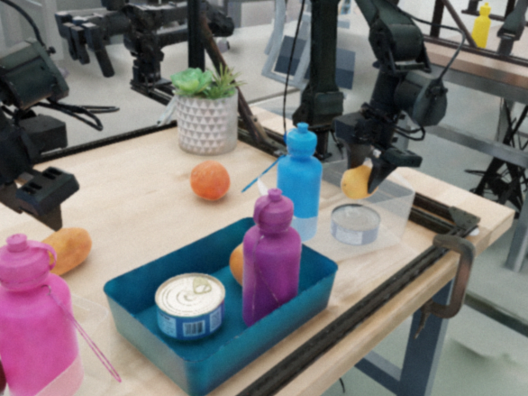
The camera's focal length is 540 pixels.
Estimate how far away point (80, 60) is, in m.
1.306
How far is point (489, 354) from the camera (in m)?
1.881
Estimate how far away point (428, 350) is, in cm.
121.3
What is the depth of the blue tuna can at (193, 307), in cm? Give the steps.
Real size ≈ 8.2 cm
Endpoints: (156, 307), (224, 307)
Size in pixels = 224 − 156 = 68 px
Depth = focal length × real size ÷ size in pixels = 540 × 8.2 ÷ 68 = 65.1 cm
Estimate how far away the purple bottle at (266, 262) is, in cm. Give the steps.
Real size ≈ 6.9 cm
Endpoints: (243, 262), (300, 262)
Size in pixels = 300 − 243 = 57 px
Depth = focal length × real size ÷ size in pixels = 540 × 6.9 ÷ 57 = 65.4 cm
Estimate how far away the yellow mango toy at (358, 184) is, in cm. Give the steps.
Real size ≈ 5.3 cm
Endpoints: (353, 168), (363, 198)
Size in pixels = √((363 − 353)² + (198 − 168)²) = 32 px
Depth = focal length × real size ÷ size in pixels = 540 × 5.3 ÷ 32 = 89.4 cm
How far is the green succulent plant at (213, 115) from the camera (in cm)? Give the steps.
Real size ≈ 18.7 cm
Endpoints: (208, 68), (218, 155)
Size in pixels = √((218 − 208)² + (155 − 68)²) = 88 px
Depth = focal length × real size ÷ size in pixels = 540 × 18.7 ÷ 88 = 114.8 cm
